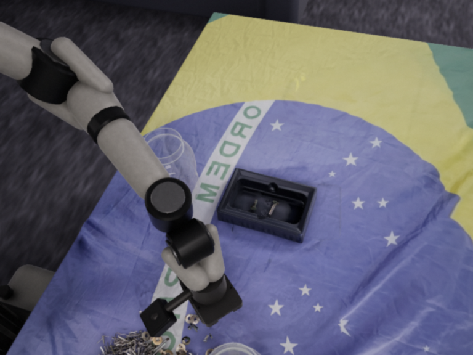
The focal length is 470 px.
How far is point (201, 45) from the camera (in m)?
1.251
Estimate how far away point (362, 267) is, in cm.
84.9
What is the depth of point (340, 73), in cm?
115.4
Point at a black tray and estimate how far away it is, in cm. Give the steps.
Position in the image: (236, 209)
Endpoints: (224, 191), (310, 216)
Span in the image = √((310 - 224)² + (216 - 191)²) = 90 px
True span ≈ 17.6 cm
Depth = focal length × true span / span in the image = 470 × 17.6 / 90 = 91.9 cm
